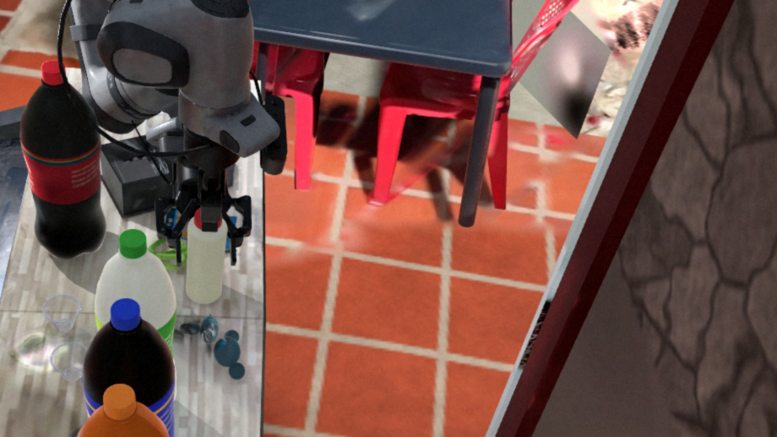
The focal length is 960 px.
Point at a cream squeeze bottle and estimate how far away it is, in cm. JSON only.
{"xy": [204, 273], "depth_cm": 140.1}
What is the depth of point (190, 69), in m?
1.126
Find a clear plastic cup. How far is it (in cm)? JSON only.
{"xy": [71, 352], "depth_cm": 132.9}
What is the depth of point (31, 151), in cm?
130.6
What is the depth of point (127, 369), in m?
1.023
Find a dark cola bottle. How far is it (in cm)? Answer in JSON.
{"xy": [51, 120], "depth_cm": 127.7}
